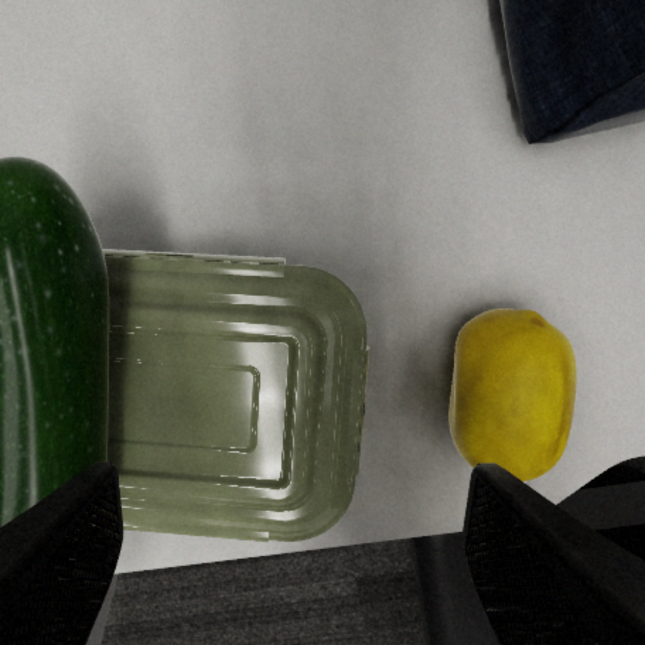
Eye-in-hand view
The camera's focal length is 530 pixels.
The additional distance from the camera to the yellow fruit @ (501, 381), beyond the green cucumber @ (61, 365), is 6.4 cm.
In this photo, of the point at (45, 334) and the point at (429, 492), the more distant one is the point at (429, 492).
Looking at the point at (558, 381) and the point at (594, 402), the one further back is the point at (594, 402).
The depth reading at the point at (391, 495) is 25.1 cm.
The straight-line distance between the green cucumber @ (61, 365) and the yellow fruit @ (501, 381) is 15.2 cm.
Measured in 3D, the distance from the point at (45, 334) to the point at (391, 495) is 17.5 cm.
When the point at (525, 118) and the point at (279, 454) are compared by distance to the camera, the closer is the point at (279, 454).
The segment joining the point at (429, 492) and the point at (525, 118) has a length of 16.5 cm.
